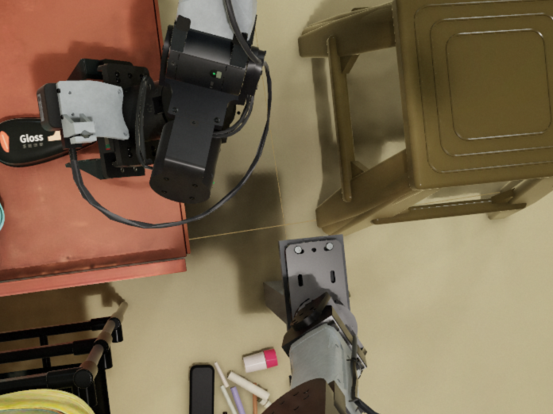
### does the camera sit more than 200 cm from the olive-brown stool at <513, 111>
Reply YES or NO.
NO

### Looking at this photo, what's the depth of point <236, 226>? Roughly is fine.
131 cm

### What's the camera depth reading for point <218, 255>? Roughly is fine.
130 cm

### In terms of distance to the camera, which is greater: point <129, 24> or point <546, 223>?
point <546, 223>

### Quick one: point <301, 402> or point <338, 207>, which is farther out from the camera?
point <338, 207>

### What's the range from the camera to point <236, 127>? Roughly is fine.
67 cm

